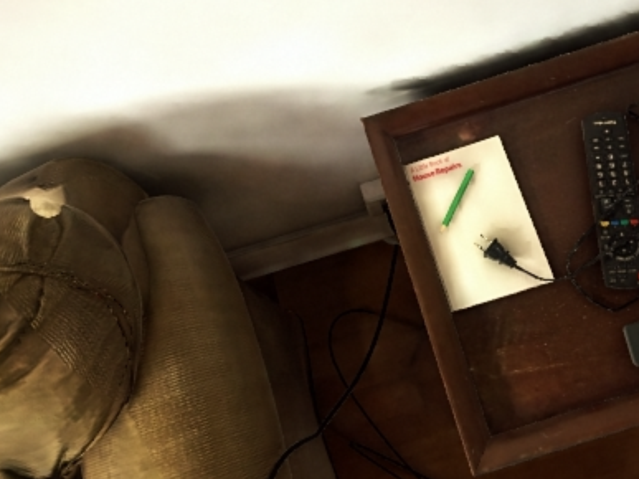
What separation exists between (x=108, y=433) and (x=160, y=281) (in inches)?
6.76

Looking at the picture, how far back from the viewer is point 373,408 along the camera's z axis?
1407 millimetres

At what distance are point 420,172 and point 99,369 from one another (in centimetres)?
41.4

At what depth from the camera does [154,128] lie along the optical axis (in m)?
0.807

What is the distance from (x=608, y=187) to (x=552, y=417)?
264 mm

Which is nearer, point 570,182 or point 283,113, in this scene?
point 570,182

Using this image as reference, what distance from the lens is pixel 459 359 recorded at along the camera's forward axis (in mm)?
735

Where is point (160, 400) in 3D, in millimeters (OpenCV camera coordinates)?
(-168, 171, 749)

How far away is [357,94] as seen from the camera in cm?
84.4

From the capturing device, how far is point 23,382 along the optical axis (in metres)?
0.676

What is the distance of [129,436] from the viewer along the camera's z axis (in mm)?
740

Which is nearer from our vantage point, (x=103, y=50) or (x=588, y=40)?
(x=103, y=50)

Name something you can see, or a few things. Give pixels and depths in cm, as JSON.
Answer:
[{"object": "black cable", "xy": [499, 253], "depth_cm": 74.8}, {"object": "white booklet", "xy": [481, 207], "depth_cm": 77.9}, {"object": "black remote", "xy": [603, 182], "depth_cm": 73.9}]

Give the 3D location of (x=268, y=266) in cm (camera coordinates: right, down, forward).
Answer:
(-10.7, 5.7, 146.3)

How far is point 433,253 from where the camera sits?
2.550 ft

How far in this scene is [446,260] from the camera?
77.3 cm

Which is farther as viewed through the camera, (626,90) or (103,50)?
(626,90)

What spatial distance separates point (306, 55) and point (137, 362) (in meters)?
0.387
